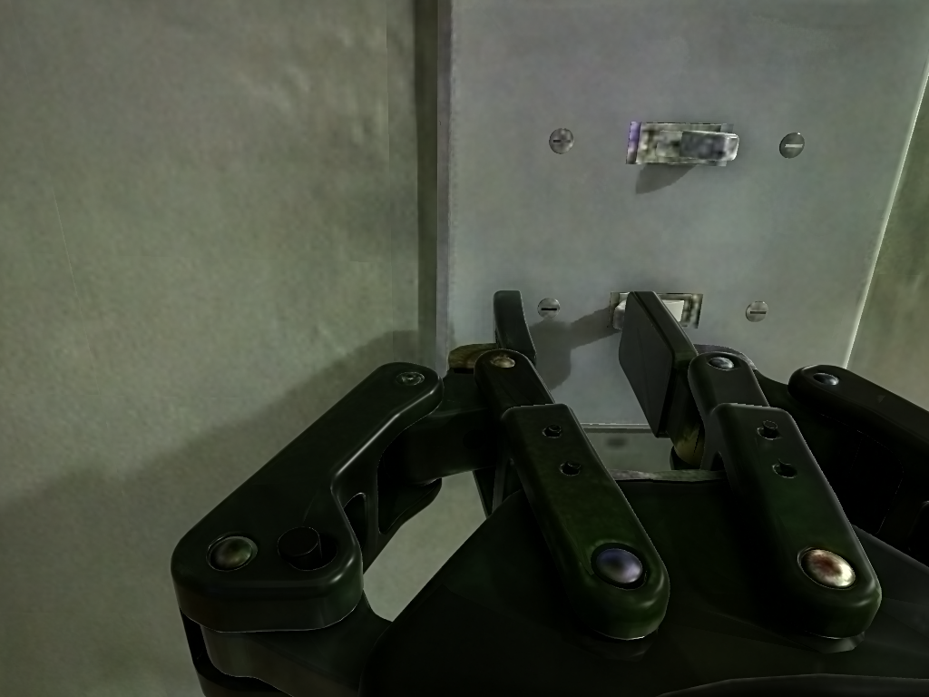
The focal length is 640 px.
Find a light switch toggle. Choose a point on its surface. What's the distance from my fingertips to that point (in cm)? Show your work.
Where the fingertips would meet: at (570, 322), depth: about 17.2 cm
Light switch toggle: at (700, 149), depth: about 16.0 cm
Ahead = object depth - fingertip depth = 16.0 - 17.2 = -1.2 cm
Right of the fingertips: about 3.1 cm
Down from the fingertips: about -4.3 cm
Straight-line distance = sqrt(ahead^2 + right^2 + down^2) = sqrt((-1.2)^2 + 3.1^2 + (-4.3)^2) = 5.4 cm
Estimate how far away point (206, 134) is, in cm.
16.7
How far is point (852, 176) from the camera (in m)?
0.169
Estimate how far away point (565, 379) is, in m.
0.191
